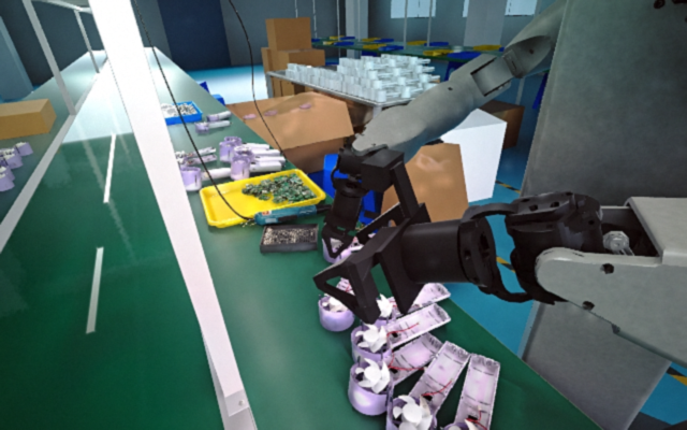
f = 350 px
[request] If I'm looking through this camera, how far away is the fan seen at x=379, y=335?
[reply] 54.7 cm
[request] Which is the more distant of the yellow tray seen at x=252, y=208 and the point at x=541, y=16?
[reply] the yellow tray seen at x=252, y=208
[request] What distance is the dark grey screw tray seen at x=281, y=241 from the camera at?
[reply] 84.1 cm
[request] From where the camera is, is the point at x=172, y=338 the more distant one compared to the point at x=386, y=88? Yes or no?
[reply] no
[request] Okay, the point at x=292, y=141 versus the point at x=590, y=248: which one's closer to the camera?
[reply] the point at x=590, y=248
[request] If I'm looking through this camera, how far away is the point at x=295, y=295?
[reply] 69.5 cm
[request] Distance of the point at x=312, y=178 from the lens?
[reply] 226.9 cm
